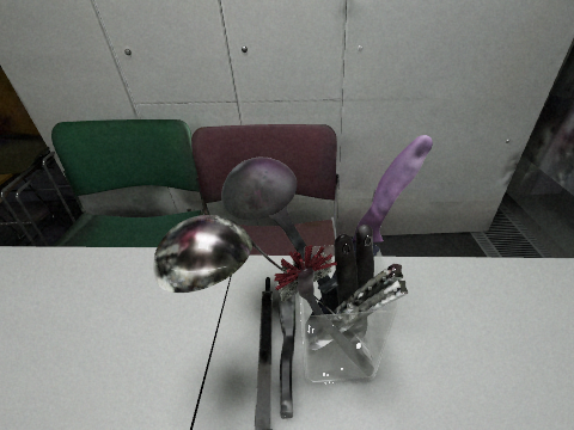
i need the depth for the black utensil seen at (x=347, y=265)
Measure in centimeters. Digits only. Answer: 36.0
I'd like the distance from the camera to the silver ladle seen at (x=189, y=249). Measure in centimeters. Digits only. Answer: 25.6
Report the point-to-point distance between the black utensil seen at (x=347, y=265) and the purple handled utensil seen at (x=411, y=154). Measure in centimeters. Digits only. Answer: 14.1
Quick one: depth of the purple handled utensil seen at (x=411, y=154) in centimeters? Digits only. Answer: 32.7
